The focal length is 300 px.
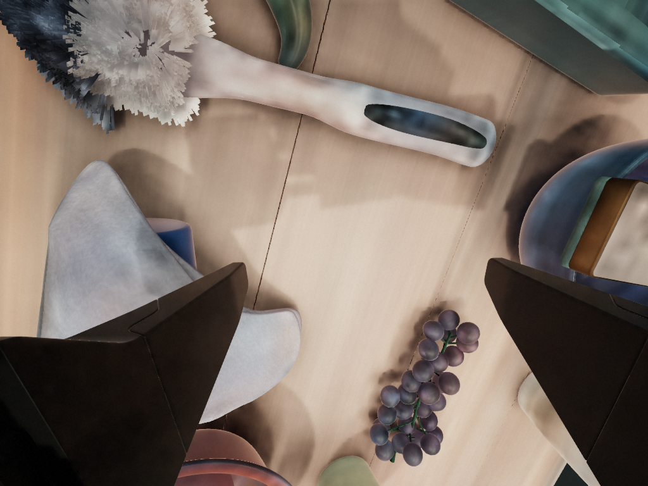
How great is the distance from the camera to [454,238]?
24.4cm

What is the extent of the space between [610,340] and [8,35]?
0.253m

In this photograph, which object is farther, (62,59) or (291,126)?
(291,126)

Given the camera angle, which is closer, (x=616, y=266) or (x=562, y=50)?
(x=616, y=266)

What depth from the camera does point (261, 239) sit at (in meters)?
0.204

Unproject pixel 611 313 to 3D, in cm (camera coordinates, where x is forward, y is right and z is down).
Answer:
(6.3, 6.0, 1.5)

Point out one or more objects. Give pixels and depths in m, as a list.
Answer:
- dark purple grapes (402, 408): 0.261 m

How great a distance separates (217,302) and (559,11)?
19.1 cm

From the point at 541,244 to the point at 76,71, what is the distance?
27.2 cm

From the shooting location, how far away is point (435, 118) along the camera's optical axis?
0.189 meters

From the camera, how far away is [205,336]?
0.082 metres

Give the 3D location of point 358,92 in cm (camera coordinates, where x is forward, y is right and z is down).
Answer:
(17.1, 2.0, -8.5)

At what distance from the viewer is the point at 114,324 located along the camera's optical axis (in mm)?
65

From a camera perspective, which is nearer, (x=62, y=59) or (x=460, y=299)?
(x=62, y=59)

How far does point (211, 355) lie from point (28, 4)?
14.8 centimetres

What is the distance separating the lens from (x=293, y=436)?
10.34 inches

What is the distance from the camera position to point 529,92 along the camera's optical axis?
0.222 meters

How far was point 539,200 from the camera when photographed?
0.713ft
